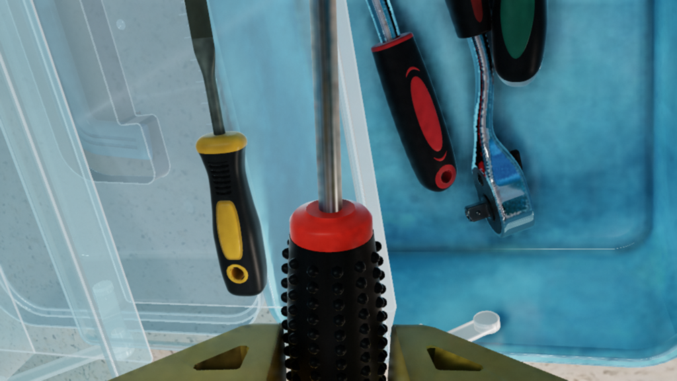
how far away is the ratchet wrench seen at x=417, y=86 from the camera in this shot 0.242 m
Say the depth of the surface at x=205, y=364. 0.072 m
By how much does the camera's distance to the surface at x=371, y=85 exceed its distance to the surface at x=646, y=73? 0.037 m
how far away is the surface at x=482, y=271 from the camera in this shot 0.266 m
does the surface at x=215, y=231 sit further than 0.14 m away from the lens yes
